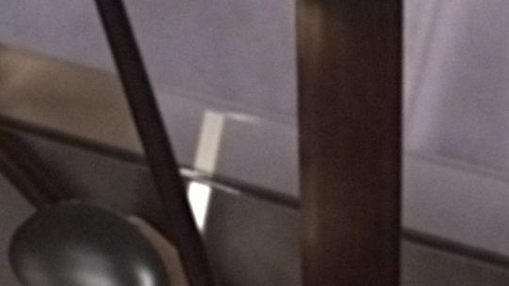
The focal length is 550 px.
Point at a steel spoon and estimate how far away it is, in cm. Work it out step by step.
Position in the image: (54, 267)
Endpoints: (9, 242), (171, 283)
Size in the image = sqrt((171 - 9)^2 + (283 - 242)^2) = 167 px
Actual size: about 4.6 cm
Distance = focal length * actual size / size in the image = 550 * 4.6 / 167 = 15.1 cm
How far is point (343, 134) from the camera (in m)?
0.08
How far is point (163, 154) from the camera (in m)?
0.09
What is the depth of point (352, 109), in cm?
8.2
